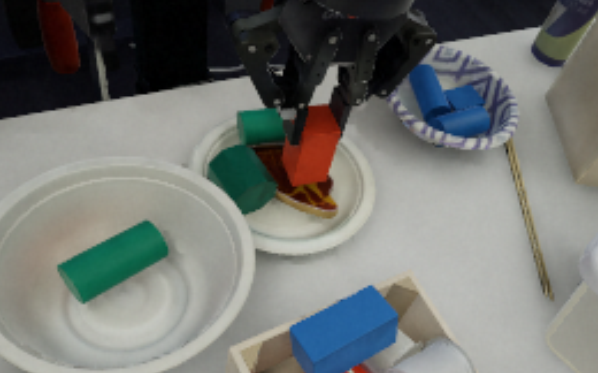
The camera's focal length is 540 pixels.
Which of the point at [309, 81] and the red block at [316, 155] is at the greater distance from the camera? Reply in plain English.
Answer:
The red block at [316, 155] is further.
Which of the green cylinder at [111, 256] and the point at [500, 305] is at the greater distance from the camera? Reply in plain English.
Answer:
The point at [500, 305] is further.
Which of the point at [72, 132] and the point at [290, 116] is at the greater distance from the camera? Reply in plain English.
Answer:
The point at [72, 132] is further.
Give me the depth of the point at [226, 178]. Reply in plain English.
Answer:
The point at [226, 178] sits about 42.5 cm away.
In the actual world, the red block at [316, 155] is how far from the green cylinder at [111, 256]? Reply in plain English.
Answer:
It's about 15.4 cm.
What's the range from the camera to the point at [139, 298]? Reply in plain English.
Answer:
Roughly 38.3 cm from the viewpoint.
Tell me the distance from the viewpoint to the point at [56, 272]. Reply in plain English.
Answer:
38.7 cm or so.
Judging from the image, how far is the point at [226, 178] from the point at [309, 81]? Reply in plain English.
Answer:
Around 11.7 cm.
